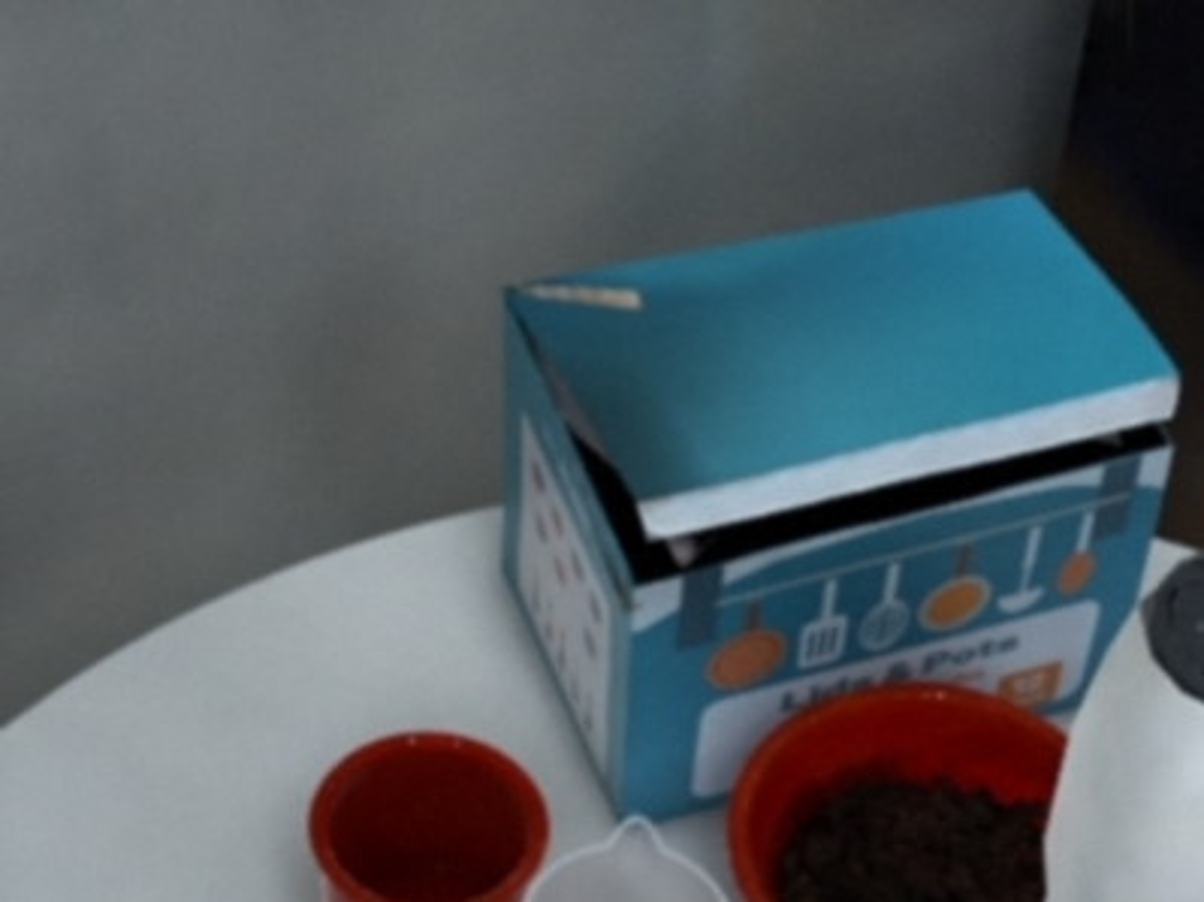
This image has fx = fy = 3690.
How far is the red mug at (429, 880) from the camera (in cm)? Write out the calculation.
Physical size ~ 8.6 cm
Edge pixels: (322, 894), (539, 866)
Size in pixels = sqrt((539 - 322)**2 + (894 - 866)**2) = 219 px
Distance = focal length * physical size / size in pixels = 3690 * 8.6 / 219 = 144.9 cm
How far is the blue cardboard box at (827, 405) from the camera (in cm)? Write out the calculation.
Physical size ~ 18.6 cm
Edge pixels: (795, 232), (879, 684)
Size in pixels = sqrt((879 - 795)**2 + (684 - 232)**2) = 460 px
Distance = focal length * physical size / size in pixels = 3690 * 18.6 / 460 = 149.2 cm
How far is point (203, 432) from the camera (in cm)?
182.9
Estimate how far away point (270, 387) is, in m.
1.845
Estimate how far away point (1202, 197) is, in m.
2.049
